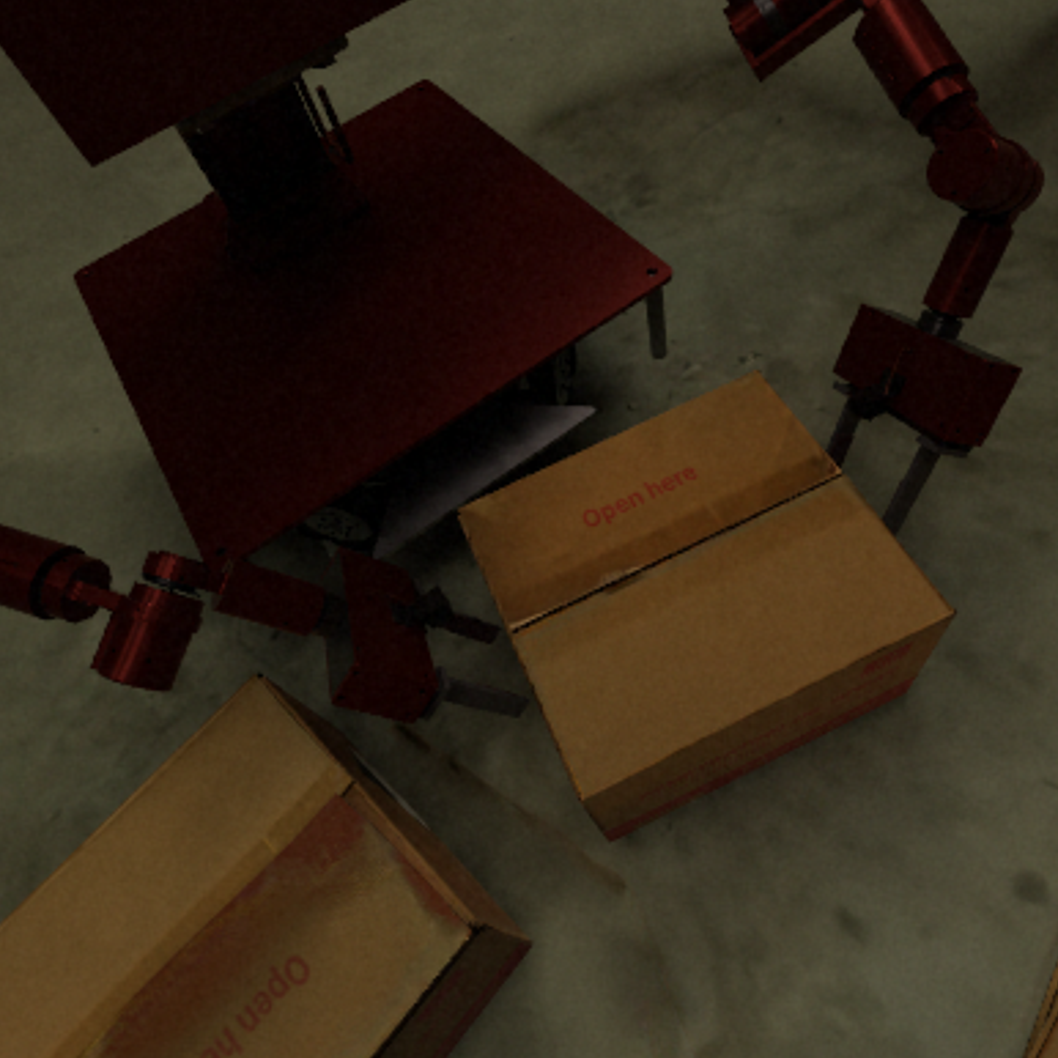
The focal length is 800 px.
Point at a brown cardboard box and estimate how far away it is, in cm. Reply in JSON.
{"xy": [678, 571], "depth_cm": 70.5}
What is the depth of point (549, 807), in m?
0.828
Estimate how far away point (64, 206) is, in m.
1.644
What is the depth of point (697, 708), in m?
0.644
